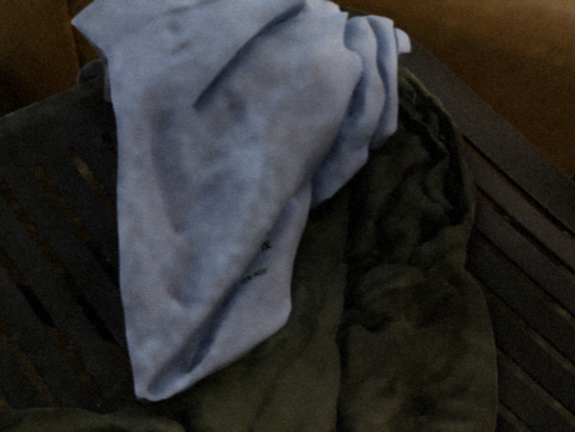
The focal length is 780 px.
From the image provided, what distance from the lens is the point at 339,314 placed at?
0.48 meters

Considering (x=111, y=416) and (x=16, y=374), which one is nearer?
(x=111, y=416)

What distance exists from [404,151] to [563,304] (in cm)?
14.7

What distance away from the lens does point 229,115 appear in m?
0.48

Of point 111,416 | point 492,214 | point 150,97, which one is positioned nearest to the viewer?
point 111,416

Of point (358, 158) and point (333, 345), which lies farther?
point (358, 158)

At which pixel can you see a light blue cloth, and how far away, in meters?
[203, 250], 0.462 meters

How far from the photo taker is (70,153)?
1092mm

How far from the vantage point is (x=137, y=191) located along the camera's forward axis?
0.45 meters

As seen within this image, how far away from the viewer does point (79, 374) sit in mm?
936

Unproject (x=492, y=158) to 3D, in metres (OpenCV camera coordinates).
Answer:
(0.151, -0.042, 0.569)

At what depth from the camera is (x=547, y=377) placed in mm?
483

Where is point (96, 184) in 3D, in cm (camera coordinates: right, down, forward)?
(-25.9, -4.3, 107.0)

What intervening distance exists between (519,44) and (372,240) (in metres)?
0.31

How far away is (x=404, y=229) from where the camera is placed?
20.22 inches

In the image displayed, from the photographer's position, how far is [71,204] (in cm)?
53.2

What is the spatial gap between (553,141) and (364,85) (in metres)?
0.38

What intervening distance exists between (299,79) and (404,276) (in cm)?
13.9
